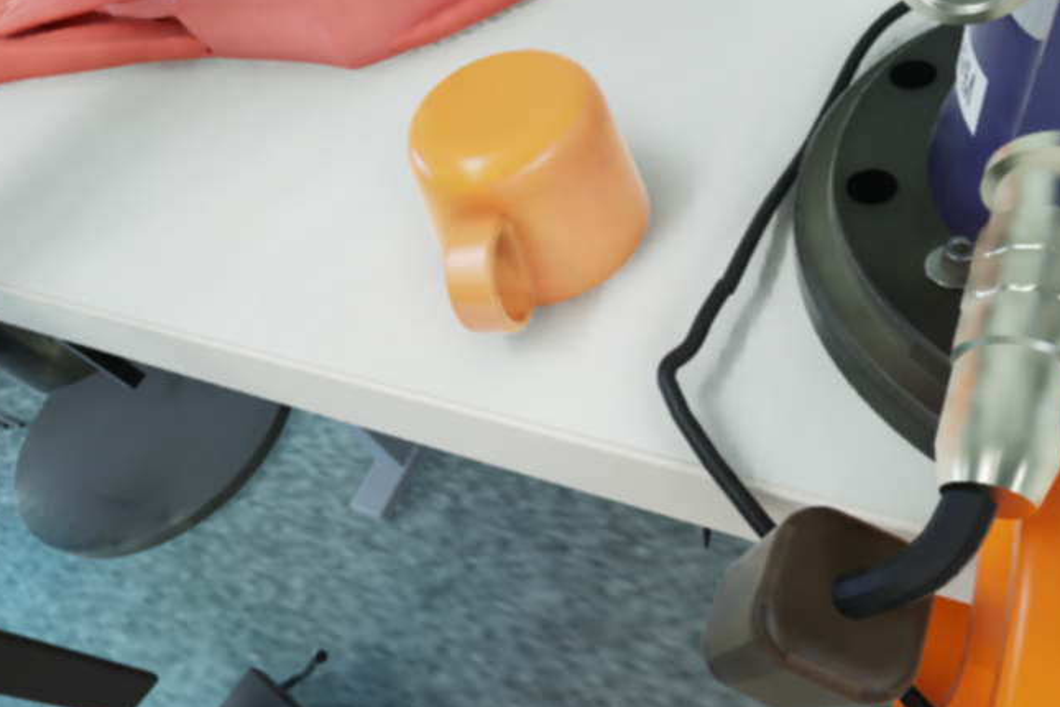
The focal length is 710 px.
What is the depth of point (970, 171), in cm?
13.7
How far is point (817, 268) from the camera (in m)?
0.157
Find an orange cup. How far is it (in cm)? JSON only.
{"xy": [518, 170], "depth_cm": 15.6}
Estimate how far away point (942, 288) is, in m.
0.140
